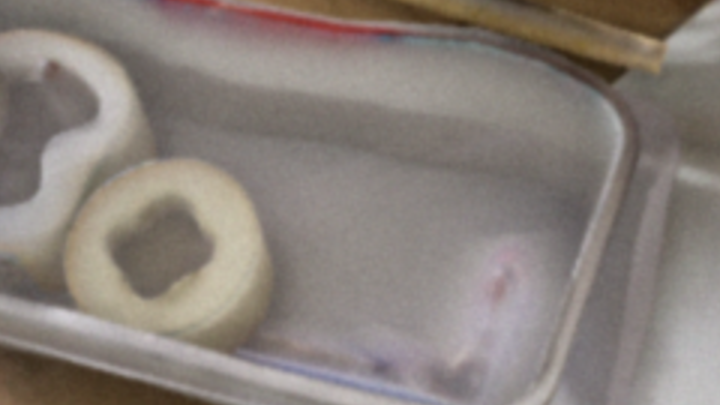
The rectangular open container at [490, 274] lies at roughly 566 mm from the camera.
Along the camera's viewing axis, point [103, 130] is 595 mm out.
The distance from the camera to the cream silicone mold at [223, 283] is 565 mm.
